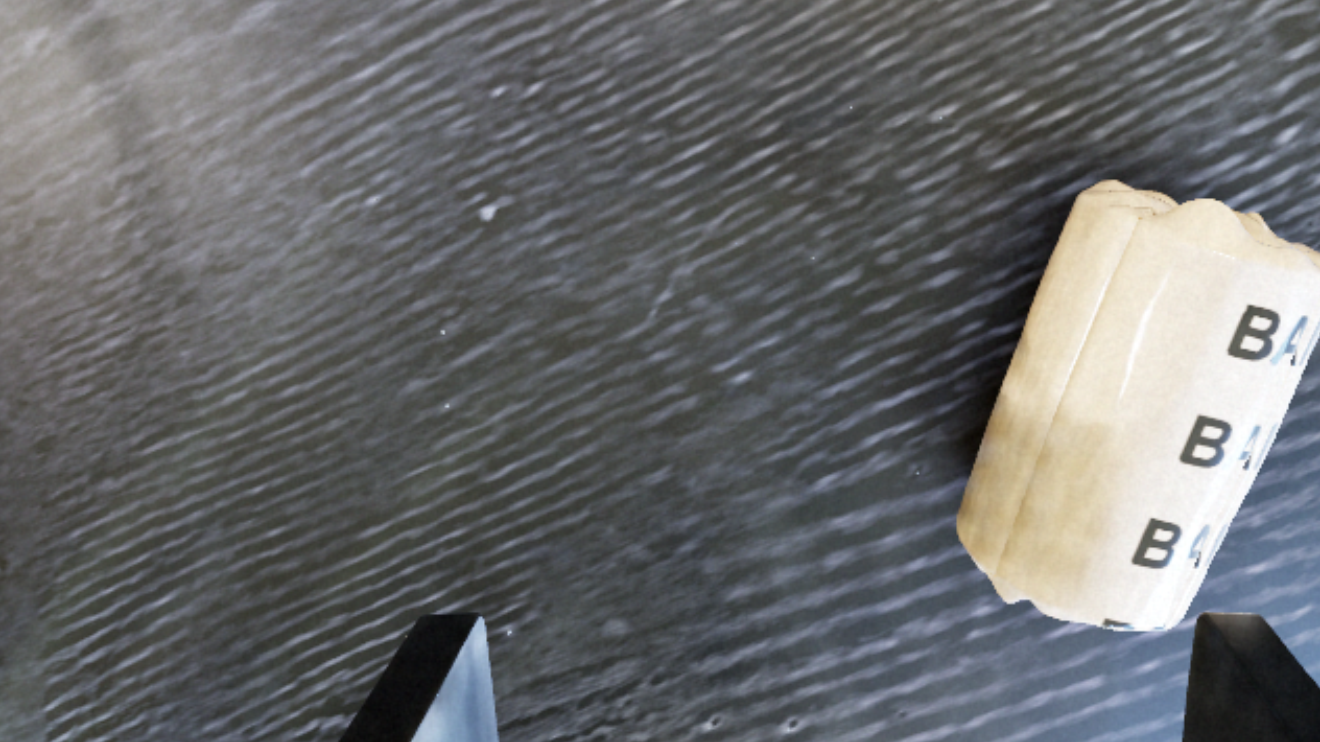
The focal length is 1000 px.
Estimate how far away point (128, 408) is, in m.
0.220
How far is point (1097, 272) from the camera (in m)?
0.180
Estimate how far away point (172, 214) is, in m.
0.209
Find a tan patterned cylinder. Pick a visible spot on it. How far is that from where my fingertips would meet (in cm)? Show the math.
Where the fingertips would meet: at (834, 628), depth ≈ 13.3 cm
Tan patterned cylinder: at (1068, 481), depth ≈ 18.3 cm
Ahead = object depth - fingertip depth = 18.3 - 13.3 = 5.0 cm
Right of the fingertips ≈ 4.5 cm
Down from the fingertips ≈ -1.2 cm
Distance = √(ahead² + right² + down²) = √(5.0² + 4.5² + (-1.2)²) = 6.8 cm
